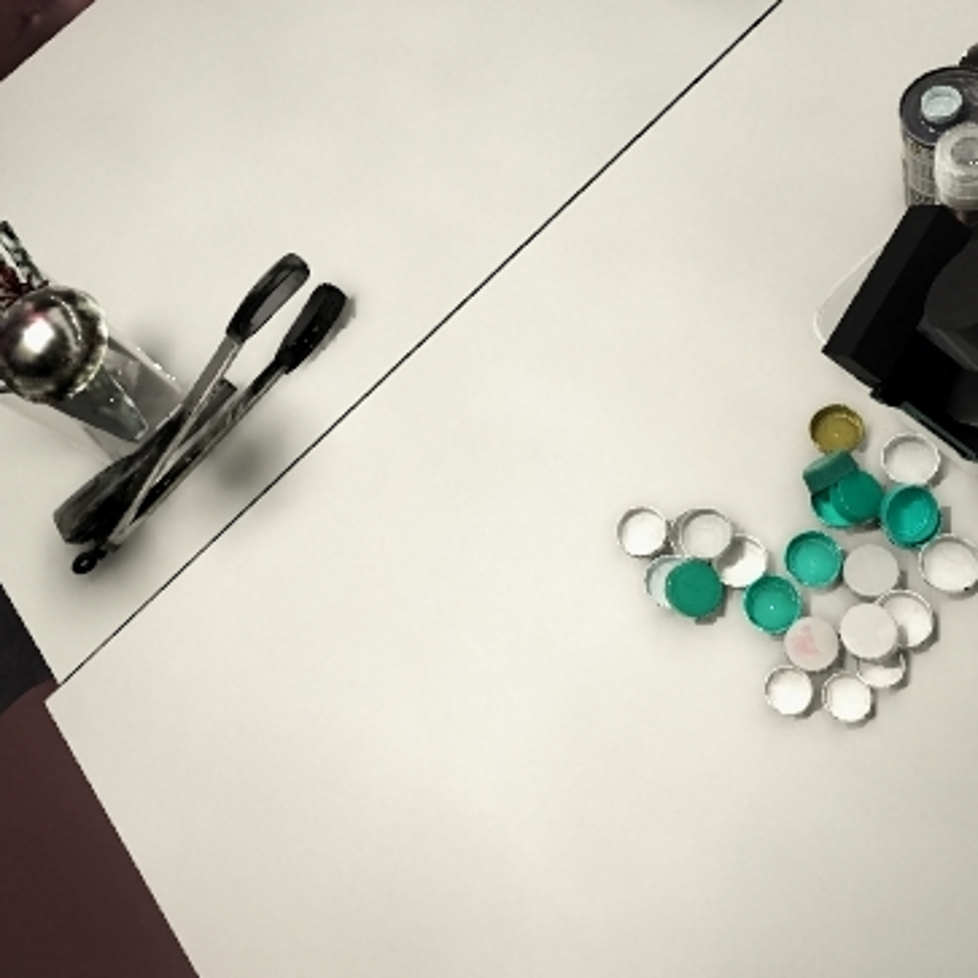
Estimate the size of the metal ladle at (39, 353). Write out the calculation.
True span ≈ 8.4 cm
Endpoints: (8, 385), (94, 299)
Apparent span = sqrt((94 - 8)^2 + (385 - 299)^2) = 122 px
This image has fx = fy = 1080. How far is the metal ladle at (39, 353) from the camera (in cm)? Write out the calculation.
Distance from the camera = focal length * true span / apparent span = 1080 * 8.4 / 122 = 74.4 cm
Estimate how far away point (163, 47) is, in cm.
129.4
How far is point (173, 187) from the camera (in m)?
1.180
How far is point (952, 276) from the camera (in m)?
0.512
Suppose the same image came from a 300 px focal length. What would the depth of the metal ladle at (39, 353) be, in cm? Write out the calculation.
Distance from the camera = focal length * true span / apparent span = 300 * 8.4 / 122 = 20.7 cm
